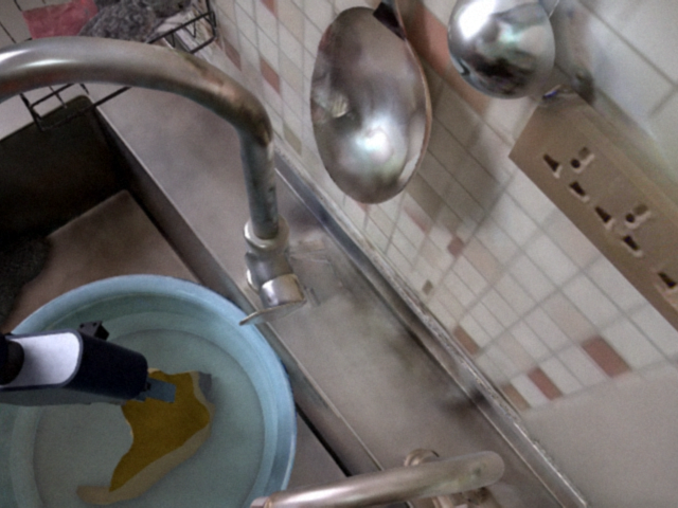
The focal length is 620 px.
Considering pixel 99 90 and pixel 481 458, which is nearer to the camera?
pixel 481 458

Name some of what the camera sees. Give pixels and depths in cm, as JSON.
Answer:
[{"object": "hanging steel ladle", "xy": [392, 92], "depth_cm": 40.4}, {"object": "chrome tap handle", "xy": [283, 288], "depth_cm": 55.6}, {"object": "wire rack", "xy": [25, 102], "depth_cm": 54.3}, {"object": "metal tap spout", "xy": [127, 59], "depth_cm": 32.5}]

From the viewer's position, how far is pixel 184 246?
812mm

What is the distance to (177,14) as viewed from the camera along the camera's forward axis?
59.0 cm

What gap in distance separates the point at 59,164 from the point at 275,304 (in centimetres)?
42.4

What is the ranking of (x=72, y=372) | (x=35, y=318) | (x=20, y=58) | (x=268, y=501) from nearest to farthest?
(x=20, y=58) → (x=268, y=501) → (x=72, y=372) → (x=35, y=318)

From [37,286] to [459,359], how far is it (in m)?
0.590

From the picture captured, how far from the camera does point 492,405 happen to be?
0.606m

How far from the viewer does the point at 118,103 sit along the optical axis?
0.740m

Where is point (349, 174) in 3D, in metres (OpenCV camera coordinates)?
(0.007, -0.056, 0.438)

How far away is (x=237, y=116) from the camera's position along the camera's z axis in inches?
14.84

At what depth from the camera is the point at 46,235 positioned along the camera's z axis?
0.885 metres

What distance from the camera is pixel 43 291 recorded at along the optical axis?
2.809 feet

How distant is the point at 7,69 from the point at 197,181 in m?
0.394

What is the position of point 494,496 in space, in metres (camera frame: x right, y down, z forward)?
(0.151, 0.237, 0.607)

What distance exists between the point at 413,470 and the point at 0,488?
21.98 inches

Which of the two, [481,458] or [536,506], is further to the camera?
[536,506]

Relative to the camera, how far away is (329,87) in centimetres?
44.1
